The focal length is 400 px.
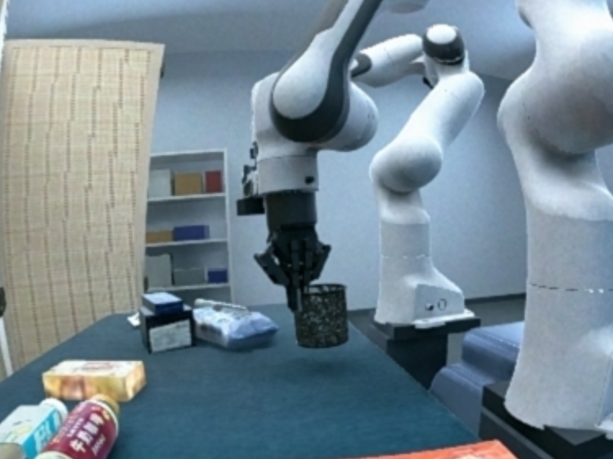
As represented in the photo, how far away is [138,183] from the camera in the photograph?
1.278 meters

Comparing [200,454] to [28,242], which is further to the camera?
[28,242]

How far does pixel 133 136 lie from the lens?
1.274m

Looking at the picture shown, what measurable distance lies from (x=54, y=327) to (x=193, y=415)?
931 millimetres

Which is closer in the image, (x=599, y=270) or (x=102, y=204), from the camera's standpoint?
(x=599, y=270)

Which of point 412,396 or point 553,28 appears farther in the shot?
point 412,396

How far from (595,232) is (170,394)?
1.836 feet

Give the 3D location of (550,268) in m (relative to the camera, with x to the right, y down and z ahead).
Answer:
(0.233, 0.031, 0.337)

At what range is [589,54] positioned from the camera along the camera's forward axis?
0.251 m

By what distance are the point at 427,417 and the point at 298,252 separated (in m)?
0.288

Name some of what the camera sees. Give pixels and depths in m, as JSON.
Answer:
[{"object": "yellow box", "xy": [84, 373], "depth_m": 0.496}, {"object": "black mesh pen holder", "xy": [306, 338], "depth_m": 0.581}, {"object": "black box", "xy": [162, 329], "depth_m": 0.735}, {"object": "light blue wipes pack", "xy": [223, 330], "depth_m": 0.730}]

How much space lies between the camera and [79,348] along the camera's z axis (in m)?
0.760

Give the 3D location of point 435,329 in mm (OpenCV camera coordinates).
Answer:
(264, 198, 773)

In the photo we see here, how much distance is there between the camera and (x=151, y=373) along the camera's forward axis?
608mm

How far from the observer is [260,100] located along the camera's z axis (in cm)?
55.5

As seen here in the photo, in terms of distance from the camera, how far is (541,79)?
12.50 inches

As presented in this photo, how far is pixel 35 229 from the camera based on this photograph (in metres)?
1.078

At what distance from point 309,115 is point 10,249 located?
1115 mm
